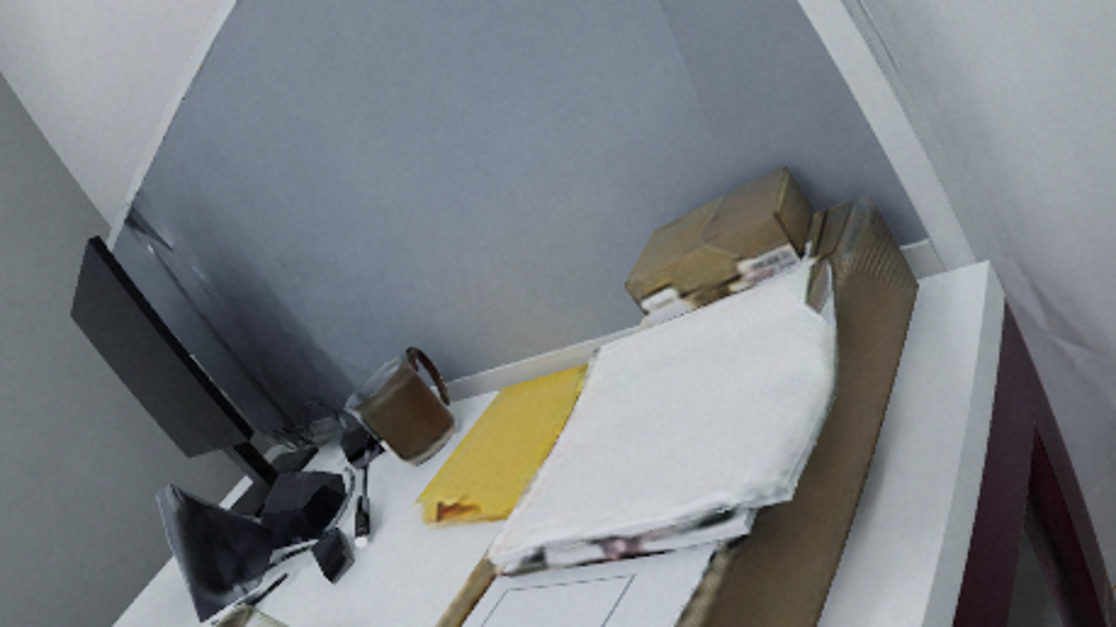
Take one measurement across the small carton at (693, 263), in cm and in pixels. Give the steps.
Actual size ≈ 14.4 cm
Edge pixels: (629, 295), (809, 206)
Size in the image = √((809 - 629)² + (295 - 206)²) = 201 px
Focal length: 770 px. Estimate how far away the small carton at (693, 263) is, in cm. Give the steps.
Depth = focal length · actual size / size in the image = 770 · 14.4 / 201 = 55.2 cm
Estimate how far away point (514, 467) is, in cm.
71.2
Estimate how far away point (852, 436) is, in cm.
41.0
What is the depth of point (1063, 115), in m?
0.468
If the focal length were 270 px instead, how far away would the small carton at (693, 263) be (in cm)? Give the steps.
Depth = focal length · actual size / size in the image = 270 · 14.4 / 201 = 19.3 cm
